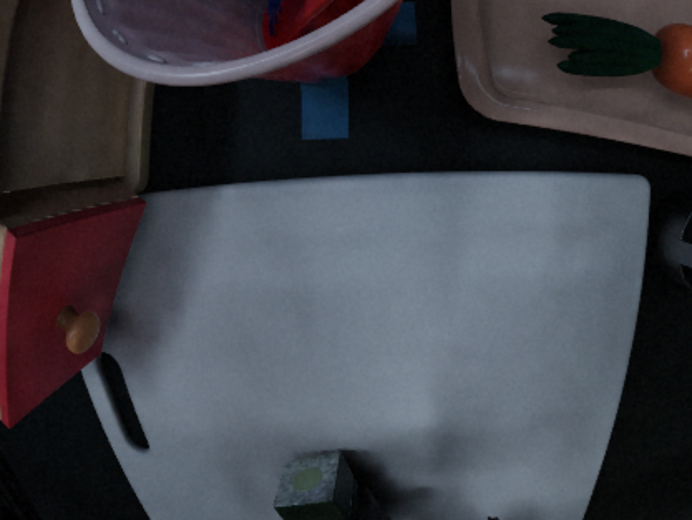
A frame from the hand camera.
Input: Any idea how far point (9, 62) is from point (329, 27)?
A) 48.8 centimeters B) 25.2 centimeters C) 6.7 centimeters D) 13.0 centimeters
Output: D) 13.0 centimeters
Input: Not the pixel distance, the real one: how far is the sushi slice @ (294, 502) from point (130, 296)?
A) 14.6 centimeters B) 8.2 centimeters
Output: A) 14.6 centimeters
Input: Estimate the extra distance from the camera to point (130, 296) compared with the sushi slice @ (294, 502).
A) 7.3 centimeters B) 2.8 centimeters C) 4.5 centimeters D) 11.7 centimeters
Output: B) 2.8 centimeters
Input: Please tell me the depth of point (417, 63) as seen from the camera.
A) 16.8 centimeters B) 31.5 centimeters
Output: A) 16.8 centimeters
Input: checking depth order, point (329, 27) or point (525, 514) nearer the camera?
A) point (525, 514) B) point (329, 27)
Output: B) point (329, 27)
